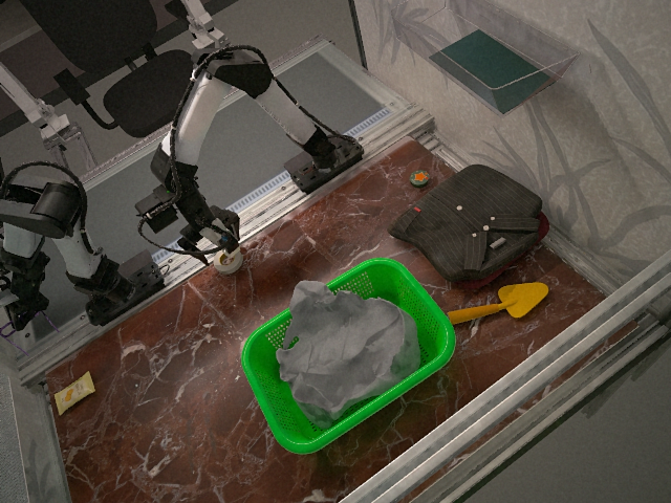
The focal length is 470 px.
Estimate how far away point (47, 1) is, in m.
1.96
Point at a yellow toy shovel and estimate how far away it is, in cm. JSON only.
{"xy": [531, 292], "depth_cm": 95.1}
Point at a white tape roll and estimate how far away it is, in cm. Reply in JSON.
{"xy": [225, 270], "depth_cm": 115.1}
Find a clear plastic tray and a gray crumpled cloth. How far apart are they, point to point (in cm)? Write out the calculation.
Clear plastic tray: pixel (423, 19), depth ≈ 95.4 cm
Gray crumpled cloth: pixel (326, 383), depth ≈ 91.2 cm
Difference across the image ≈ 75.0 cm
Depth difference = 95.4 − 91.2 = 4.2 cm
Total distance = √(difference across the image² + depth difference²) = √(75.0² + 4.2²) = 75.1 cm
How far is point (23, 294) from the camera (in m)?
1.09
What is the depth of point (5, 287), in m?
1.08
